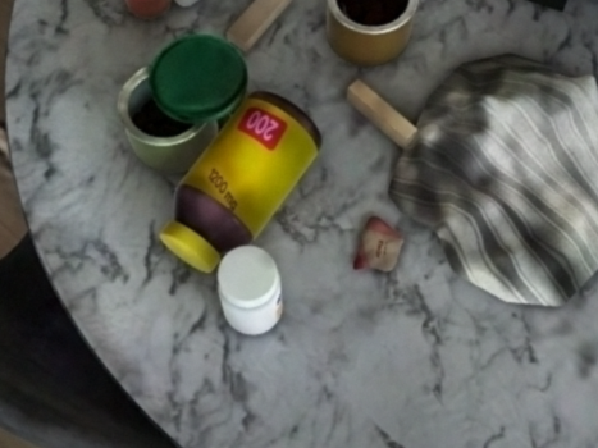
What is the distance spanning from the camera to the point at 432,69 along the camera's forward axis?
927 mm

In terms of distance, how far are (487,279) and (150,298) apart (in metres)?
0.297

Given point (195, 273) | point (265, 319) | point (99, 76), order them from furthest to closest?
point (99, 76) → point (195, 273) → point (265, 319)

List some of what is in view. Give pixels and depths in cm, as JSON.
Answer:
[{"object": "small white bottle", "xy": [240, 279], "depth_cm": 75.1}, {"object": "striped cloth", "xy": [526, 224], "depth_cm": 84.9}, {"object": "small packet", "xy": [380, 245], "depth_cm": 85.2}, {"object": "green lid", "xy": [201, 69], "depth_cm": 84.9}, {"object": "yellow bottle", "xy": [228, 214], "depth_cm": 79.3}, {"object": "open can", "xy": [360, 31], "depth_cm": 87.0}]

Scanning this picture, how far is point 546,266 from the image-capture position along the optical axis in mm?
835

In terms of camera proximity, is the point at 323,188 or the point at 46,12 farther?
the point at 46,12

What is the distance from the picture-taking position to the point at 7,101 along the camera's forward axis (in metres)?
0.917

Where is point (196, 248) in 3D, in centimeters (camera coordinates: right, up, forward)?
(-8.5, -2.1, 79.2)

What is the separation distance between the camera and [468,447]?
0.797m

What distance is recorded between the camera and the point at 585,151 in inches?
33.99

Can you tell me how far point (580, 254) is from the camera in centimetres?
84.0

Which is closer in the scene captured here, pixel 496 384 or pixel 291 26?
pixel 496 384

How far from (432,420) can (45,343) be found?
46.0 cm

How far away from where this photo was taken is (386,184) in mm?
883

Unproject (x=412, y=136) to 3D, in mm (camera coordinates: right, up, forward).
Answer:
(105, 81, 881)

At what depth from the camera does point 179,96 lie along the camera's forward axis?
83.9cm

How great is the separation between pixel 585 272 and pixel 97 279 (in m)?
0.430

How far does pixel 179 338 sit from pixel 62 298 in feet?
0.369
